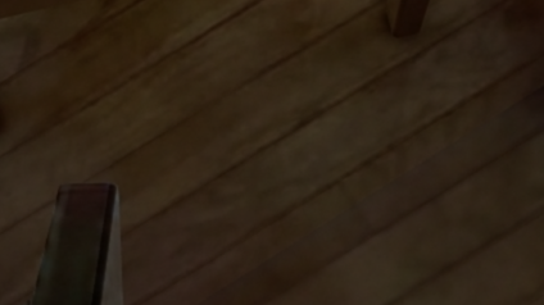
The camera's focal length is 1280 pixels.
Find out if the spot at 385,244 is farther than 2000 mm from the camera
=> No
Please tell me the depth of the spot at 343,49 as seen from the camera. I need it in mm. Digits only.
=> 1141
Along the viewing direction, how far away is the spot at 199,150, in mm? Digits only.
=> 1127
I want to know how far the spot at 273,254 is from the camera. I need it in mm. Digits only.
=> 1126
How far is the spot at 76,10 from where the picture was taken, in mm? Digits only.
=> 1128
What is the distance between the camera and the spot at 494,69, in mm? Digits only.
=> 1149
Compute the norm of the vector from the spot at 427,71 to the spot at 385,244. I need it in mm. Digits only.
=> 157
